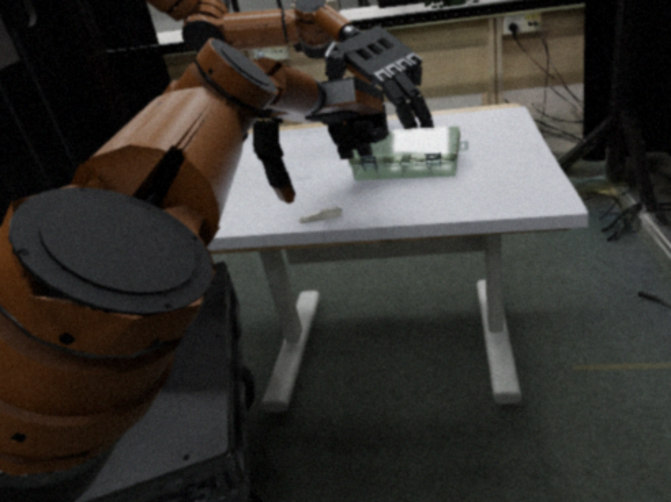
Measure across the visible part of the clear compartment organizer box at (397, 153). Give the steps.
Physical size ≈ 20.4 cm
Opposite edges: (354, 156), (466, 150)
Size in the image = √((466 − 354)² + (156 − 150)²) = 112 px
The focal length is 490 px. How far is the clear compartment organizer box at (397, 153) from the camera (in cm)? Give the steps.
Depth = focal length × physical size ÷ size in the image = 490 × 20.4 ÷ 112 = 89.2 cm
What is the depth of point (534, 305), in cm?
148.8
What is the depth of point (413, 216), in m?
0.764
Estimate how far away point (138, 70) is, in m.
1.971
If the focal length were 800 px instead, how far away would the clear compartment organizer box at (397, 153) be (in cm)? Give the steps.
Depth = focal length × physical size ÷ size in the image = 800 × 20.4 ÷ 112 = 145.7 cm
